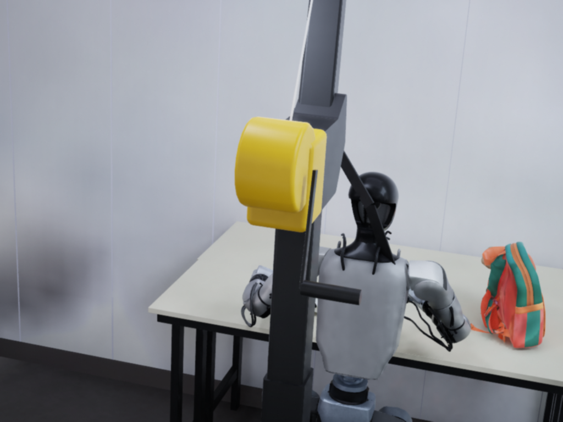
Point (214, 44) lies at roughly 3.2 metres from the camera.
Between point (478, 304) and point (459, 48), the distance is 0.8 metres.
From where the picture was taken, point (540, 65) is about 2.9 metres away.
